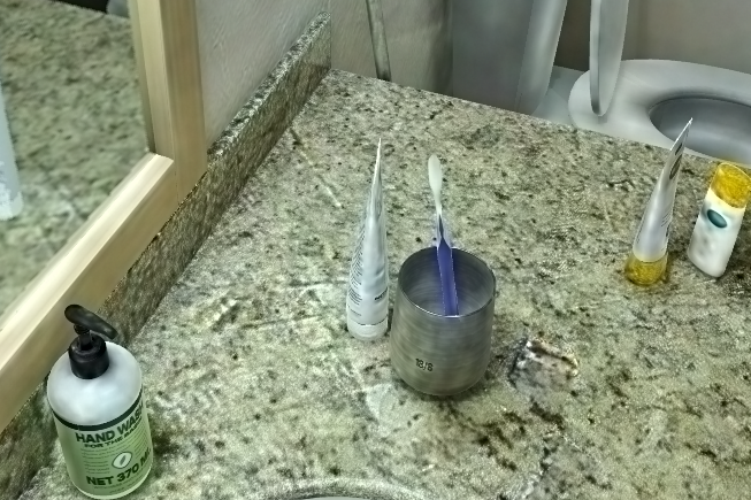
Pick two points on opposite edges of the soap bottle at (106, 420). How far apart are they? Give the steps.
Physical size ≈ 6.6 cm
Opposite edges: (57, 433), (147, 410)
Size in pixels = √((147 - 57)² + (433 - 410)²) = 93 px
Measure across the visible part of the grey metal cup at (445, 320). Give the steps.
Physical size ≈ 8.0 cm
Opposite edges: (393, 315), (492, 326)
Size in pixels = √((492 - 393)² + (326 - 315)²) = 100 px
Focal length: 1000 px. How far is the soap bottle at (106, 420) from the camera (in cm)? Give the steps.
Distance from the camera = focal length · physical size / size in pixels = 1000 · 6.6 / 93 = 71.0 cm
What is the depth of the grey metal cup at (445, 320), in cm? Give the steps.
Distance from the camera = focal length · physical size / size in pixels = 1000 · 8.0 / 100 = 80.0 cm
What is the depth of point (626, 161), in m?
1.095
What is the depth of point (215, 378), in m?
0.864
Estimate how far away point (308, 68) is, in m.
1.160
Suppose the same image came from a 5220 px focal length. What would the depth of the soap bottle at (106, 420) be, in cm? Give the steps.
Distance from the camera = focal length · physical size / size in pixels = 5220 · 6.6 / 93 = 370.5 cm
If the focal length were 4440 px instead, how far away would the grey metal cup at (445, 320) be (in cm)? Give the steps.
Distance from the camera = focal length · physical size / size in pixels = 4440 · 8.0 / 100 = 355.2 cm
